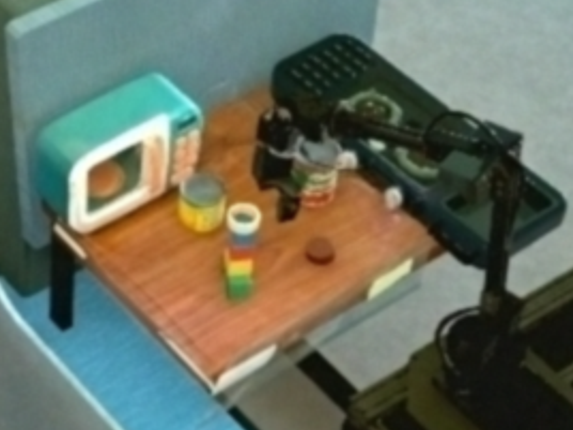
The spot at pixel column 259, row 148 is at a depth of 212 cm.
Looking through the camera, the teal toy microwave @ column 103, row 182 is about 228 cm away.
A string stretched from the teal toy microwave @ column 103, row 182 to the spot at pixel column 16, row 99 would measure 17 cm.
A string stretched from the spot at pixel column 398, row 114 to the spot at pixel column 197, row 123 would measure 33 cm.
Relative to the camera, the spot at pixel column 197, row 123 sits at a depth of 233 cm.
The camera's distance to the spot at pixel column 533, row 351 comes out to 230 cm.
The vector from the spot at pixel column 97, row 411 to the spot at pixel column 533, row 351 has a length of 65 cm.
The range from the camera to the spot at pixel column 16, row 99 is 222 cm.
